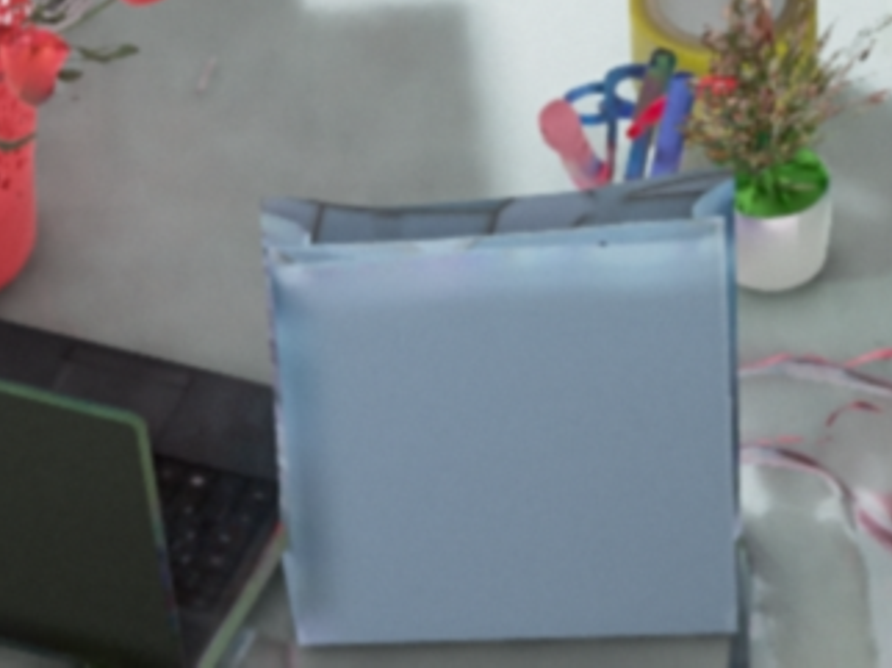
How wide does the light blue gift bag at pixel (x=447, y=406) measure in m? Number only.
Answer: 0.26
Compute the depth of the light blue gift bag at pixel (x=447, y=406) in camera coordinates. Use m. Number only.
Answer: 3.97
